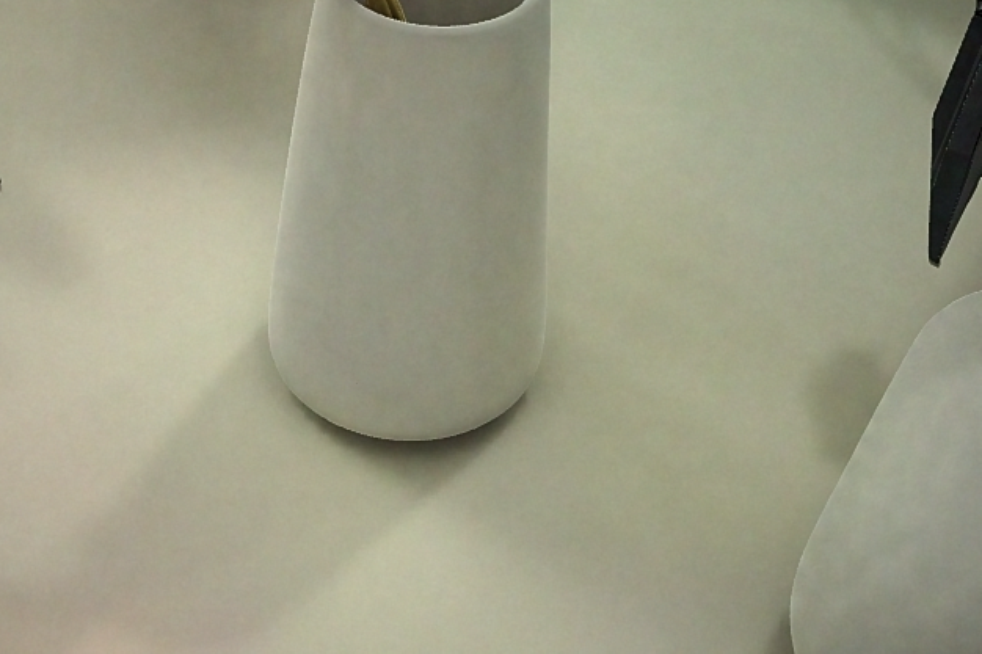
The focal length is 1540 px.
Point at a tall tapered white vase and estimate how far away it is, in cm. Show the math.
Location: (386, 297)
Edge pixels: (280, 205), (547, 209)
Apparent size = sqrt((547 - 280)^2 + (209 - 205)^2) = 267 px
True size: about 7.2 cm
Depth = focal length * true size / apparent size = 1540 * 7.2 / 267 = 41.5 cm
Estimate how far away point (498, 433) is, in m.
0.45
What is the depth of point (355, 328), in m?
0.41
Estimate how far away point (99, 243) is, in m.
0.50
